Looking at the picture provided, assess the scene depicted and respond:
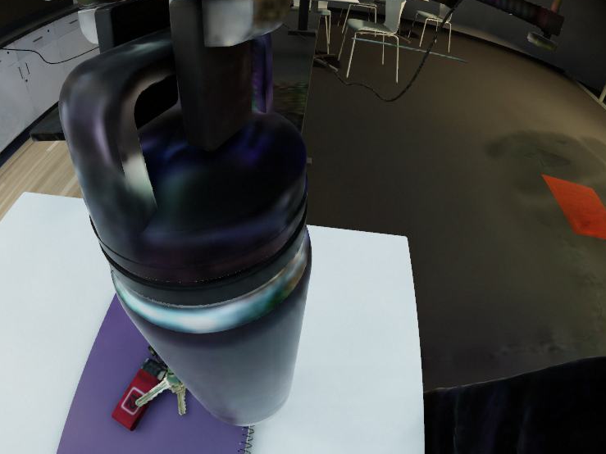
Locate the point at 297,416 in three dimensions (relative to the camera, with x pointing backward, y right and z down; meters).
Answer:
(-0.301, -0.006, 0.199)

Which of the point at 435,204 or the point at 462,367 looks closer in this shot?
the point at 462,367

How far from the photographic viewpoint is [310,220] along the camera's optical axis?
4.944 feet

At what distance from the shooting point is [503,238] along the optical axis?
4.946 feet

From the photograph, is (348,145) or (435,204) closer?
(435,204)

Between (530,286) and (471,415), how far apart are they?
56.53 inches

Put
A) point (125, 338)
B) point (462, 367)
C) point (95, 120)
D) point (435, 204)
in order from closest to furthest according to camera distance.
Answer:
point (95, 120) → point (125, 338) → point (462, 367) → point (435, 204)

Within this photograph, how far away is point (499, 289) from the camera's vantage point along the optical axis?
128.8 cm

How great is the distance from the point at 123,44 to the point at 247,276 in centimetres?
7.1

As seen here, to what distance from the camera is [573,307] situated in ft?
3.982

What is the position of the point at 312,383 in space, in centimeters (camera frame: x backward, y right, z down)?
(-32.8, 1.1, 17.1)

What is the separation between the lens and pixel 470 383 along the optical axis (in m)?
0.998

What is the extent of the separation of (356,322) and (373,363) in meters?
0.057

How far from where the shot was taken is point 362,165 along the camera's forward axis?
6.001 ft

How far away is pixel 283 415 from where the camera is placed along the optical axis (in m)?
0.300

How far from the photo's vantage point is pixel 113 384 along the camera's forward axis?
0.939 ft

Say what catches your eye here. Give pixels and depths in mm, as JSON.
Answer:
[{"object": "water bottle", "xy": [258, 333], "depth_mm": 108}, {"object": "keys", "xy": [139, 388], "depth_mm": 281}]

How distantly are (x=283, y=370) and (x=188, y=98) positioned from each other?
145mm
